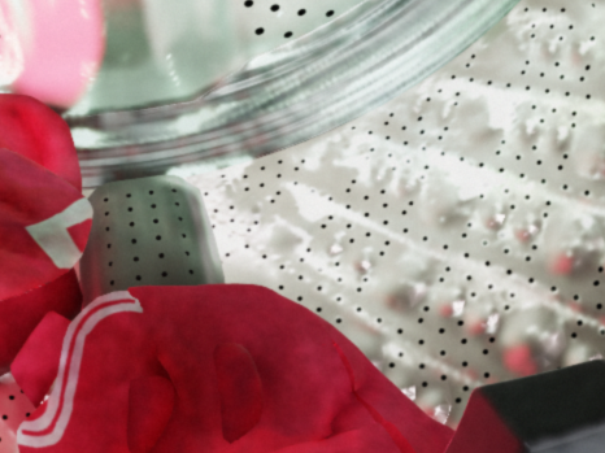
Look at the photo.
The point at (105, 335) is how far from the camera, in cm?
roughly 19.1 cm

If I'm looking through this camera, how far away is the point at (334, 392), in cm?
roughly 20.0 cm

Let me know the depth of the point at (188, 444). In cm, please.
roughly 17.5 cm

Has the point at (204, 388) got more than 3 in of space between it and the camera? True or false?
true

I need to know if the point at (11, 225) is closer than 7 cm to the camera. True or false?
false

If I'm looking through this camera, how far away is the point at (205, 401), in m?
roughly 0.185 m

